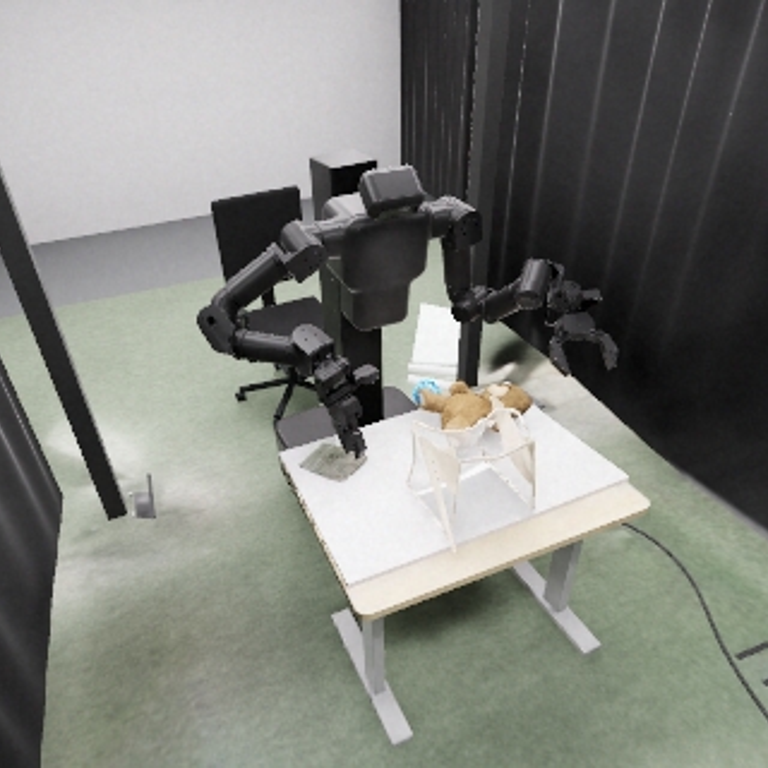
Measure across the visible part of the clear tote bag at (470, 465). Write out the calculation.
Actual size ≈ 32.6 cm
Edges: (417, 498), (530, 430)
Size in the image = √((530 - 417)² + (498 - 430)²) = 132 px
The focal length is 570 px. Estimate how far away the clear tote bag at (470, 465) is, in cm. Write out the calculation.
Depth = focal length × actual size / size in the image = 570 × 32.6 / 132 = 140.8 cm
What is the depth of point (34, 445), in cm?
200.3
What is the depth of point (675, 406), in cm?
208.5
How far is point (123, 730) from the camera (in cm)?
168.2
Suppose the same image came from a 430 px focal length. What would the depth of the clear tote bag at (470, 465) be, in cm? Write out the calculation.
Depth = focal length × actual size / size in the image = 430 × 32.6 / 132 = 106.2 cm
